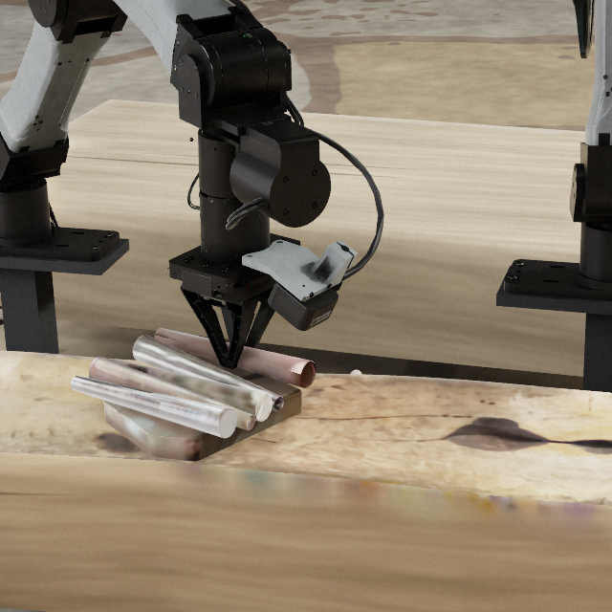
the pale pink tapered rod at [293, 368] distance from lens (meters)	1.37
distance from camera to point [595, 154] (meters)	1.51
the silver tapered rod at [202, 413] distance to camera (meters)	1.30
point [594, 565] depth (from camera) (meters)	1.26
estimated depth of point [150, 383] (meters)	1.36
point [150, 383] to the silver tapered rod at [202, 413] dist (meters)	0.07
